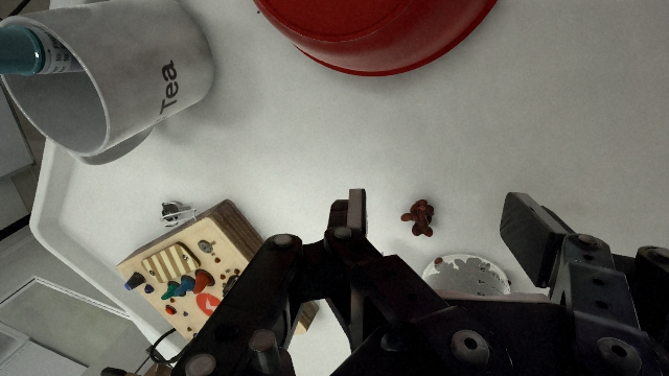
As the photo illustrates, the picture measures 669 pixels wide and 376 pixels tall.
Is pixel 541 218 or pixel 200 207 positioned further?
pixel 200 207

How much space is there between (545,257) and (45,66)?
0.797 feet

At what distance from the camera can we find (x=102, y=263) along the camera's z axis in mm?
503

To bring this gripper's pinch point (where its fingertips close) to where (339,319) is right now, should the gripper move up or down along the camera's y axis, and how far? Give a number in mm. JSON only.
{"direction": "down", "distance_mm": 32}

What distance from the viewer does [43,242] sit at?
1.583ft

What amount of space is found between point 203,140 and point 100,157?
3.05 inches

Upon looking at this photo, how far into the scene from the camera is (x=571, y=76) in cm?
20.7

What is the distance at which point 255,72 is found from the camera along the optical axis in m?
0.274

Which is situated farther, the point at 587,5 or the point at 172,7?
the point at 172,7

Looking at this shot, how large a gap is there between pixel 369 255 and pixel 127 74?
0.188 meters

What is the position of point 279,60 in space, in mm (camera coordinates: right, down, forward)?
(-38, -89, 262)

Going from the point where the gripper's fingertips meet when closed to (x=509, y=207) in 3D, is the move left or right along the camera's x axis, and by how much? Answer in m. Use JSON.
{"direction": "right", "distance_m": 0.028}

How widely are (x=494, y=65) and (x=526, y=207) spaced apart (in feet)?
0.363

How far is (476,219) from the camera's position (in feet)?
0.899

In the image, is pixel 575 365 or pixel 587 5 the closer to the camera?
pixel 575 365

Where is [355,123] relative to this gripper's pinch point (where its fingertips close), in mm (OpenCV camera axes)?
(-27, -54, 99)

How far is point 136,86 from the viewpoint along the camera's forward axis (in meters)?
0.223

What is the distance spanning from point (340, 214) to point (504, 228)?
7.1 cm

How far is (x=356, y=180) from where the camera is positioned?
0.960ft

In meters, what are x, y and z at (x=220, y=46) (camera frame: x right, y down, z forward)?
(-0.083, -0.102, 0.273)

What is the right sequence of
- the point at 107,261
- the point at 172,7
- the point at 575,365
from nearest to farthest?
the point at 575,365 < the point at 172,7 < the point at 107,261

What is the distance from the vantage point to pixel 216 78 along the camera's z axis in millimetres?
289

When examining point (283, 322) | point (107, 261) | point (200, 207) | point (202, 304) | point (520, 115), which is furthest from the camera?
point (107, 261)

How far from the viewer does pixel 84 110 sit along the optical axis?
264mm

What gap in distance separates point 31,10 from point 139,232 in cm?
135.8

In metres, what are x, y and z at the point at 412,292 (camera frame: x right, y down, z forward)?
(0.018, 0.024, 0.085)

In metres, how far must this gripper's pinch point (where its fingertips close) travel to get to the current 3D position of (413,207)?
0.107
